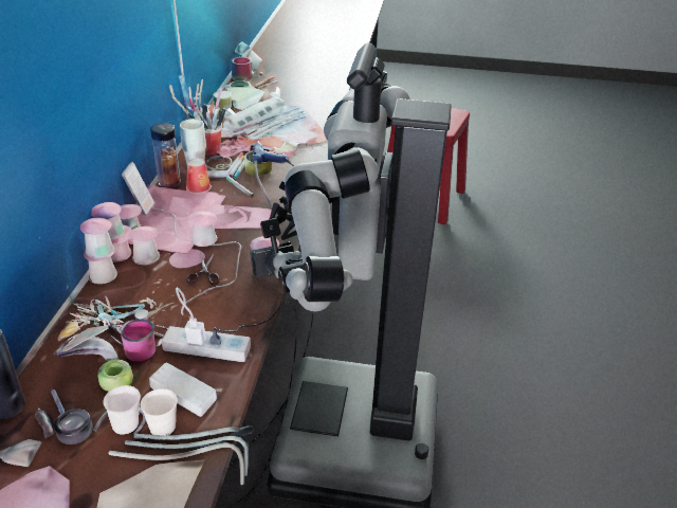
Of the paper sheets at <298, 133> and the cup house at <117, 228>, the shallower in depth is the cup house.
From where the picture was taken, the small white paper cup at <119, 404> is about 1.44 m away.
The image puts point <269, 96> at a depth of 2.74 m.
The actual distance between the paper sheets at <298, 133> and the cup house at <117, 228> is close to 0.84 m.
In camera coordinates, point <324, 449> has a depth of 2.08 m.
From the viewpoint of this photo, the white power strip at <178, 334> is 1.61 m away.
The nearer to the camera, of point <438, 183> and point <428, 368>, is point <438, 183>.
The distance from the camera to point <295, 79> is 2.87 m.
